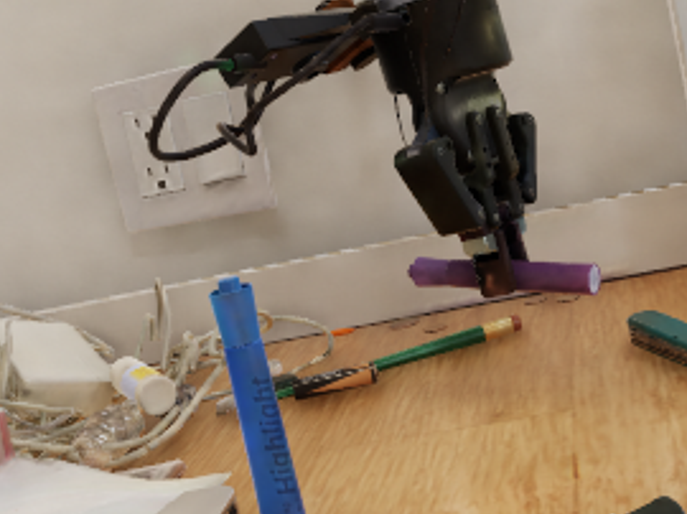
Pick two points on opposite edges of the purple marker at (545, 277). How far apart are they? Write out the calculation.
Physical span ≈ 4.9 cm
Opposite edges: (514, 276), (599, 279)
Apparent span = √((599 − 514)² + (279 − 276)²) = 85 px
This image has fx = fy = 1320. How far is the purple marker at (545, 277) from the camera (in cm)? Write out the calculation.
Depth = focal length × physical span / apparent span = 1320 × 4.9 / 85 = 76.1 cm
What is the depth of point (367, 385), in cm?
78.4
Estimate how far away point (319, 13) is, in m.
0.774
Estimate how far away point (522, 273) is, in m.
0.760
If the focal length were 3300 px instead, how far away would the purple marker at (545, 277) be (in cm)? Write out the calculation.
Depth = focal length × physical span / apparent span = 3300 × 4.9 / 85 = 190.2 cm
